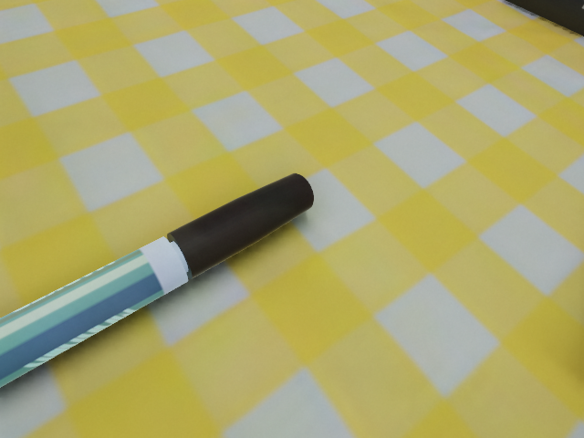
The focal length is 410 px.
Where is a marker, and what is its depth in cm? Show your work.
Pixel: (127, 294)
Opposite edges: (70, 282), (98, 332)
Span in pixels = sqrt((98 - 70)^2 + (332 - 282)^2) = 57 px
Real span ≈ 1.5 cm
Depth = focal length * real span / span in pixels = 410 * 1.5 / 57 = 10.8 cm
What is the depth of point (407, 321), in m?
0.127
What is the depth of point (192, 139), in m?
0.164
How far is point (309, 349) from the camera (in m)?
0.118
